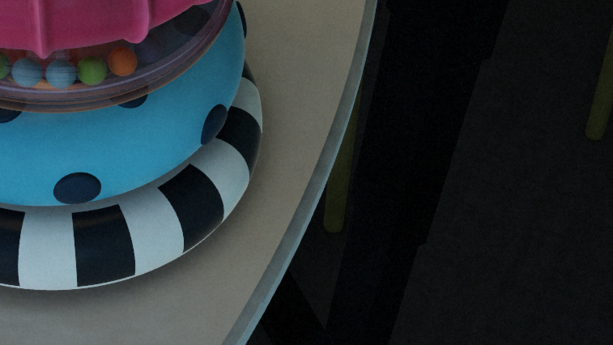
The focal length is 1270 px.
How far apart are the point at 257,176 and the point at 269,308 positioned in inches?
41.77

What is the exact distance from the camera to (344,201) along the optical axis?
1.64 meters

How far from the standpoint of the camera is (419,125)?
1.04m

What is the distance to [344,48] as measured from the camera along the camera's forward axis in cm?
38.3

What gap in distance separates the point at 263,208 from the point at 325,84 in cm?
5.1

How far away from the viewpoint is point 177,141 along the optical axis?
0.29 meters

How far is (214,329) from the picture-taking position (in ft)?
1.03

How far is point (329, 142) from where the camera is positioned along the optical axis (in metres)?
0.36

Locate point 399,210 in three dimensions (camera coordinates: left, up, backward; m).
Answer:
(-0.082, -0.033, -1.120)

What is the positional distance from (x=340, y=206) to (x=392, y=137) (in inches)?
22.05

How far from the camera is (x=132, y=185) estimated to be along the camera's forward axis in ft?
0.97

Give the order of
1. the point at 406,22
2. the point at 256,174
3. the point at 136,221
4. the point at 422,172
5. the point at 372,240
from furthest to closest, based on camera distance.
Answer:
the point at 372,240
the point at 422,172
the point at 406,22
the point at 256,174
the point at 136,221

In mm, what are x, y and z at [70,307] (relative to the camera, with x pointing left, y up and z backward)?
(58, -33, -314)

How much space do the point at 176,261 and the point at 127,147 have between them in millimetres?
49

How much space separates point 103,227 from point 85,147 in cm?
2.5

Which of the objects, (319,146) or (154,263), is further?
(319,146)

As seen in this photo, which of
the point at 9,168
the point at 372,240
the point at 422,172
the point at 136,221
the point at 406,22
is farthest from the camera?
the point at 372,240

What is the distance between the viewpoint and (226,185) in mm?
317

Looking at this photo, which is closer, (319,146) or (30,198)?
(30,198)

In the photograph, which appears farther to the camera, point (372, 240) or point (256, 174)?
point (372, 240)

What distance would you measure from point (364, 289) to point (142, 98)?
0.98m

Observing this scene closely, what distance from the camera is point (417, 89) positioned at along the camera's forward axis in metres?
1.02

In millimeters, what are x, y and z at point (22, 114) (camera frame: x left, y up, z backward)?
(63, 13, -281)
